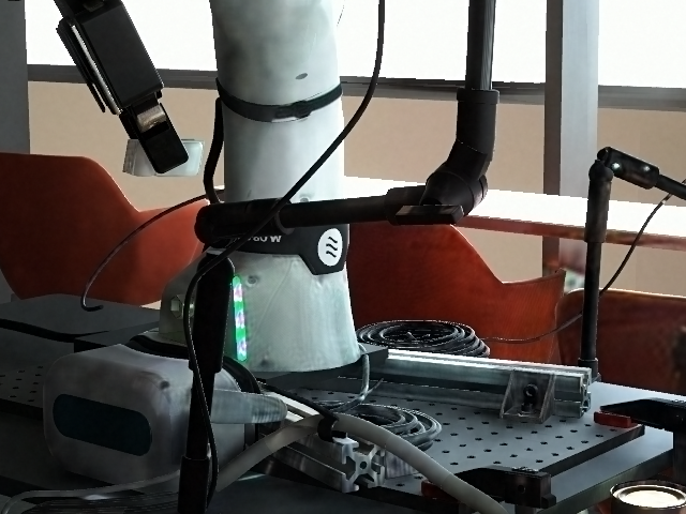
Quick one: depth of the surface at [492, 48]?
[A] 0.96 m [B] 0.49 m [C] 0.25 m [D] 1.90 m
A
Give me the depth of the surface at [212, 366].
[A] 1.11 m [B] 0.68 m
A
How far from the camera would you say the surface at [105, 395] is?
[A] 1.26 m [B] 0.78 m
A
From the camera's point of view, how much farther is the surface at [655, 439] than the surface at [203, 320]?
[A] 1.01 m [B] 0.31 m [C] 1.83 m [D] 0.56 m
B
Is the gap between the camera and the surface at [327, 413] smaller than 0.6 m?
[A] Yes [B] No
B
